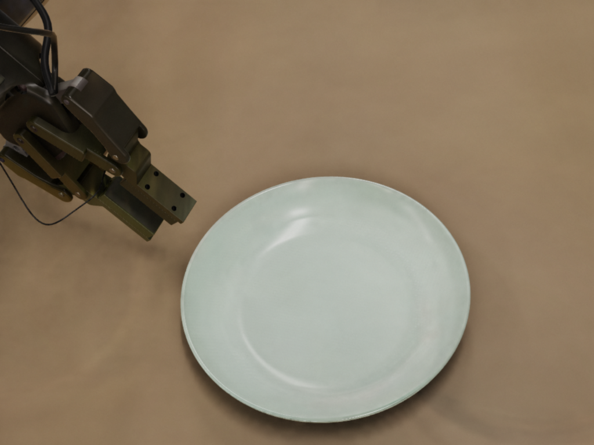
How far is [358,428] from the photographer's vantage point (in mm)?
692

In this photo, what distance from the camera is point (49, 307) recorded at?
0.77 m

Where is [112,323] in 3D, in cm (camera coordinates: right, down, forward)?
(-13.2, 7.2, 75.5)

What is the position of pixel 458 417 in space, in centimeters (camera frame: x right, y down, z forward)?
(10.5, 12.7, 69.1)

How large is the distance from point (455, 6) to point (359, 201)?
0.24 m

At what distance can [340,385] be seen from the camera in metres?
0.70

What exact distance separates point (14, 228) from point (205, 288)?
172 mm

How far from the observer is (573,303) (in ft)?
2.41

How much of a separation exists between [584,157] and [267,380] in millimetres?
302

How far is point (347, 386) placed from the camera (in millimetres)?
703

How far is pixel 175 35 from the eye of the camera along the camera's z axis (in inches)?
36.47

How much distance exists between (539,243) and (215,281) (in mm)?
235

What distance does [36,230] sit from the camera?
0.81m

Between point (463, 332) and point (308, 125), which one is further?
point (308, 125)

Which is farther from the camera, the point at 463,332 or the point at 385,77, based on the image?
the point at 385,77

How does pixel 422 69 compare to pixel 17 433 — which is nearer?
pixel 17 433

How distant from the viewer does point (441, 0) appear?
925mm

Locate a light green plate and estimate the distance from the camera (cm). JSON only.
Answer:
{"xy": [358, 339], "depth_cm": 72.6}
